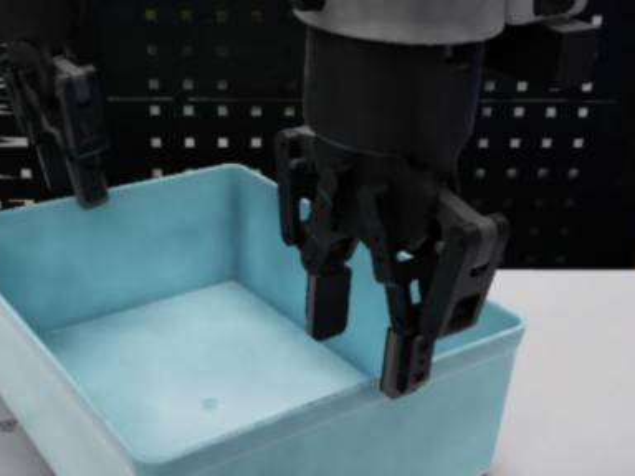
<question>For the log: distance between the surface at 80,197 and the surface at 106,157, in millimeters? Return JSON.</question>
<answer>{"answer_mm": 419}</answer>
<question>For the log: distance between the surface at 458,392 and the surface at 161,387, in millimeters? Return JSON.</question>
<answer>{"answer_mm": 226}</answer>
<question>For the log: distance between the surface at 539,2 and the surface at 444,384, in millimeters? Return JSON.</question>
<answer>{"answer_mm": 213}</answer>
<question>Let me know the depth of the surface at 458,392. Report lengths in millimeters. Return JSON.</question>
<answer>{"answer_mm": 512}</answer>
